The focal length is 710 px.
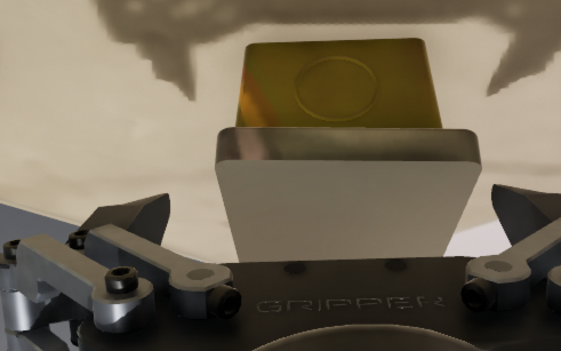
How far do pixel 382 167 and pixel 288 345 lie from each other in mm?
105

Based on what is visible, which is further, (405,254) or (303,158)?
(405,254)

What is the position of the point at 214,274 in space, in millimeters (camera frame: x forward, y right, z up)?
(125, -11, -17)

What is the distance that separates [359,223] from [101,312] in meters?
0.120

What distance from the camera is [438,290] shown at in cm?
12.9

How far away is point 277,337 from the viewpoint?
11.6 centimetres

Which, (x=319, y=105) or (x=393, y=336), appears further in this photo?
(x=319, y=105)

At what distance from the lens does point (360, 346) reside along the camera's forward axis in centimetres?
8.8

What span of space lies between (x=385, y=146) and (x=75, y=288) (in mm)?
94

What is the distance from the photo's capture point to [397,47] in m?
0.219

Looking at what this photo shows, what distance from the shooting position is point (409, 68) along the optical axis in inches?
8.44

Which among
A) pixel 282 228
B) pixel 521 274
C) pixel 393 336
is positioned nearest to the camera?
pixel 393 336

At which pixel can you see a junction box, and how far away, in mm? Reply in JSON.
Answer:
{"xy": [285, 181], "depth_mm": 200}

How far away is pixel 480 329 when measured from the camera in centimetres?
11.5

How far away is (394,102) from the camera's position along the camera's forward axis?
0.207 metres

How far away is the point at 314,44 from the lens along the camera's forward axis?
22.3 cm

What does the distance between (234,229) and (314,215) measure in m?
0.028

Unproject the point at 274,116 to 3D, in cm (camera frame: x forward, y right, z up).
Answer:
(20.8, -0.2, 1.7)
